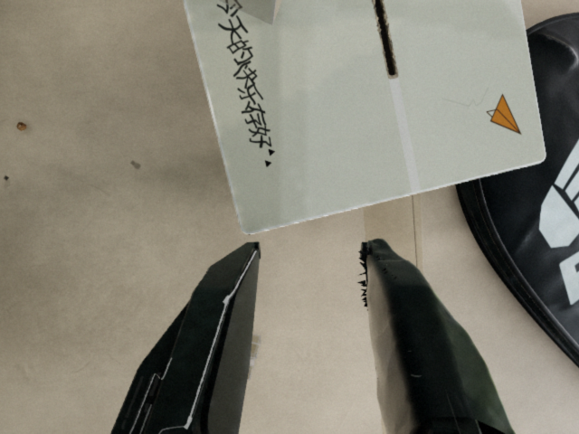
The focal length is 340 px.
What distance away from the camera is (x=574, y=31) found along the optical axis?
0.242 meters

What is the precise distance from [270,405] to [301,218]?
21.2 cm

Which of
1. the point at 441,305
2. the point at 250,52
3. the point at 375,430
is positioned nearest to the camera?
the point at 441,305

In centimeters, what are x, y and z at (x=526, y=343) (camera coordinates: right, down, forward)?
(21.0, 11.2, 28.6)

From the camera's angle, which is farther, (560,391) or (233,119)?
(560,391)

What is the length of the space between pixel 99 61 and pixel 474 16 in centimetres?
23.7

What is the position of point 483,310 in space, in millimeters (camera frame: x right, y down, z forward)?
(167, 80, 280)

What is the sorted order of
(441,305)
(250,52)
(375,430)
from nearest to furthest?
(441,305), (250,52), (375,430)

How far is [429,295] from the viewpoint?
0.063 meters

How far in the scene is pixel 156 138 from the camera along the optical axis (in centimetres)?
24.9

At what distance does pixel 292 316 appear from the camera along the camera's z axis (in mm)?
265

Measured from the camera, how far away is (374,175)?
0.119 m

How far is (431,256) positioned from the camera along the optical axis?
0.896 feet

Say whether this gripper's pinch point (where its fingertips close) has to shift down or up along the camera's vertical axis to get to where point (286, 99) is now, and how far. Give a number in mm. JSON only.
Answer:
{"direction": "up", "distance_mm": 49}

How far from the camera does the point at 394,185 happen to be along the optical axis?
12.0 cm

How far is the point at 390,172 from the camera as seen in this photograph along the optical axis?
120 mm

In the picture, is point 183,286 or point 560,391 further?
point 560,391

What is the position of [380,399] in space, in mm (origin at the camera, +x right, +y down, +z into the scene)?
(20, 39, 71)

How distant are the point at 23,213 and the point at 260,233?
0.534 feet

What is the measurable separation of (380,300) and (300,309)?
20.3 centimetres

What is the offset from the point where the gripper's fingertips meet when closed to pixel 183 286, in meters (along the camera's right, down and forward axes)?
(-0.085, 0.043, 0.159)

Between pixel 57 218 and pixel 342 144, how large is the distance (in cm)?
22.3

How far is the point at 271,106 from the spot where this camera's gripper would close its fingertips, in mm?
51

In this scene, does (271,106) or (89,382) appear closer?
(271,106)

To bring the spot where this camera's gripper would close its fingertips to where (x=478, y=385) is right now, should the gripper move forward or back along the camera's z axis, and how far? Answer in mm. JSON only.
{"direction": "back", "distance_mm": 45}

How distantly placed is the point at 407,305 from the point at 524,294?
270mm

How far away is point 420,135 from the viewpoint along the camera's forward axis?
0.393 ft
